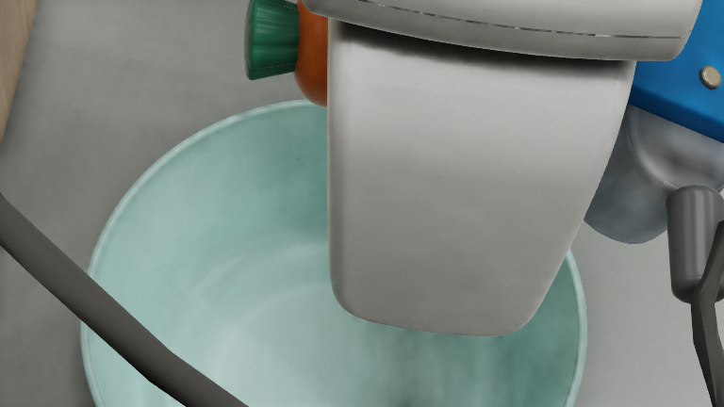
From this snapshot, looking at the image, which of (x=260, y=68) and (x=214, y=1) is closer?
(x=260, y=68)

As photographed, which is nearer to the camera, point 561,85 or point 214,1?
point 561,85

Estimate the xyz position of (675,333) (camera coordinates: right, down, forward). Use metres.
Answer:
(0.088, 0.037, 0.599)

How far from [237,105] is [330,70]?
0.275 meters

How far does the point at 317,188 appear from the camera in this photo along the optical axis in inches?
23.23

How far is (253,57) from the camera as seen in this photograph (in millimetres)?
475

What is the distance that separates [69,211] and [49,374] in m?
0.051

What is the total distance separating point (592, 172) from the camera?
1.177 feet

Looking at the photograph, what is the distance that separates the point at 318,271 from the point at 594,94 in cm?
25.2

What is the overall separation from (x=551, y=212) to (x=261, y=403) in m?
0.228

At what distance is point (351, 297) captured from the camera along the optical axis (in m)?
0.390

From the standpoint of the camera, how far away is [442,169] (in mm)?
359

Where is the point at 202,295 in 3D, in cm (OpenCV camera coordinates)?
(-4.4, 2.5, 59.0)

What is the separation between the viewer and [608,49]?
34.0 centimetres

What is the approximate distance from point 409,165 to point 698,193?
6.7 centimetres

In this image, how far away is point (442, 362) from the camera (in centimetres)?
58.7

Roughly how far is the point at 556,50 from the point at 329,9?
37 millimetres

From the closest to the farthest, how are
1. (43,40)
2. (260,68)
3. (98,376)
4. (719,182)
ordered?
(719,182)
(260,68)
(98,376)
(43,40)

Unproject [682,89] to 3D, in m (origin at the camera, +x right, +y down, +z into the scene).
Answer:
(0.061, -0.022, 0.403)

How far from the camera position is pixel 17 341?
1.931ft

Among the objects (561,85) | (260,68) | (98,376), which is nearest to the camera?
(561,85)

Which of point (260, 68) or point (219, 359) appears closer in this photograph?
point (260, 68)

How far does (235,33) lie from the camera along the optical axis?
640 mm
